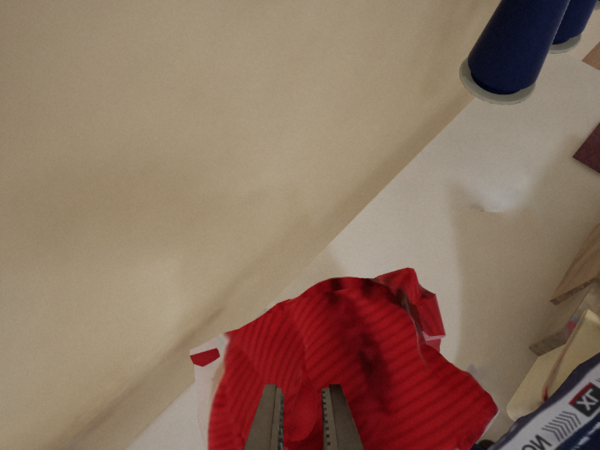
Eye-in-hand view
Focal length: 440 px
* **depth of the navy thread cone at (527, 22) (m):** 0.405
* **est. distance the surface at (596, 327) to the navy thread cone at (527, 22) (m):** 0.290
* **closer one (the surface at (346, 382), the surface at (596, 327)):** surface at (346, 382)
